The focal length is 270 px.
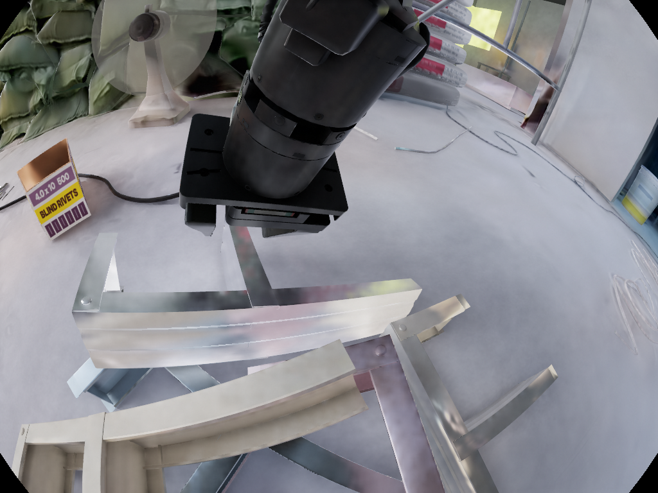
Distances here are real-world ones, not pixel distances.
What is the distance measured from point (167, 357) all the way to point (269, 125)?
0.446ft

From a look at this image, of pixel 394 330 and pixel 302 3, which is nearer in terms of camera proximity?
pixel 302 3

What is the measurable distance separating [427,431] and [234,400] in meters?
0.146

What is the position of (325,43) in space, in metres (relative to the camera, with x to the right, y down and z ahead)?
(-0.001, -0.055, 0.059)

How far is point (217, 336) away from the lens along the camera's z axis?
0.136 meters

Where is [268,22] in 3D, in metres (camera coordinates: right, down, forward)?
(-0.049, -0.182, 0.161)

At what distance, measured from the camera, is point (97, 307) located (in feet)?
0.309

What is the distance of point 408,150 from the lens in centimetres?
54.5

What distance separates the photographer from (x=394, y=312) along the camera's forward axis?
0.213 metres

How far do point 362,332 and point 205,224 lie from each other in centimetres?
14.1

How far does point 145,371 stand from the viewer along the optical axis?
0.165m

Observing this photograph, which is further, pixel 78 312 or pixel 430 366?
pixel 430 366

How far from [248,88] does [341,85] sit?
43mm

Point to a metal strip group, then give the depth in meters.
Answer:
(398, 418), 0.102 meters

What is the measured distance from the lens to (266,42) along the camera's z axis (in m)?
0.077

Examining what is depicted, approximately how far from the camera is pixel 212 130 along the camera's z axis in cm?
14.0

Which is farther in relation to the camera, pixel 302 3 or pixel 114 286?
pixel 114 286

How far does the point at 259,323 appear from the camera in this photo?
0.484 ft
